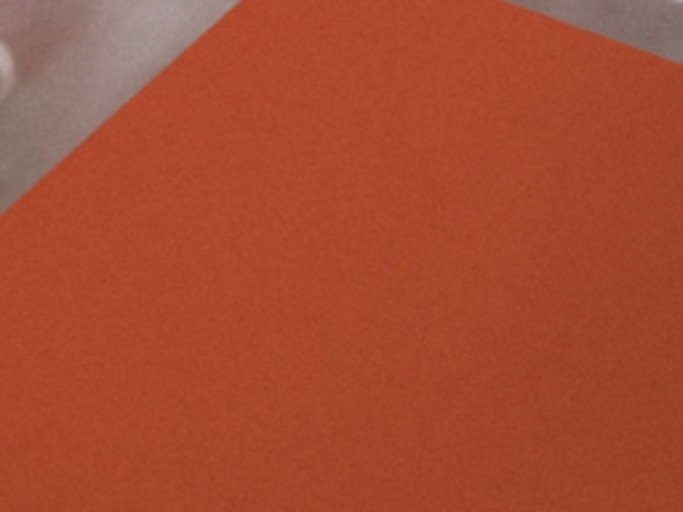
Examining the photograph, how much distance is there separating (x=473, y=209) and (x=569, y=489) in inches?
2.83

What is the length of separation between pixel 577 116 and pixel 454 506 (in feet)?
0.349

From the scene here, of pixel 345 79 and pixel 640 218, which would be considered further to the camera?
pixel 345 79

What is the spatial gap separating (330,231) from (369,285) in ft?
0.058

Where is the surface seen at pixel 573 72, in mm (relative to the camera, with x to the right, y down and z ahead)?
(64, -50, 179)

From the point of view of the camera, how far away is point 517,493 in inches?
5.45

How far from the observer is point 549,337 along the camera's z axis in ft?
0.496

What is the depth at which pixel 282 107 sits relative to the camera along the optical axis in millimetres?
183

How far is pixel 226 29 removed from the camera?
0.637 feet

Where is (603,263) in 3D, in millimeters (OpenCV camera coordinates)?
(65, 2, 157)

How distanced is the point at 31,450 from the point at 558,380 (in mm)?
122

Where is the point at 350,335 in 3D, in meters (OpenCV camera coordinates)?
(0.002, 0.019, 0.157)

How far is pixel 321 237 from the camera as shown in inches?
6.58

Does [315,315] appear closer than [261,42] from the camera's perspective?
Yes

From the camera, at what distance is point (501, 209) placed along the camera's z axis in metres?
0.165

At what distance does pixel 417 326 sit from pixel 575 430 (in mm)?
44

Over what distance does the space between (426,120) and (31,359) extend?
4.50 inches

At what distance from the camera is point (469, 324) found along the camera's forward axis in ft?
0.507

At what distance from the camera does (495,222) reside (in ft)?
0.538

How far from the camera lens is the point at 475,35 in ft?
0.611
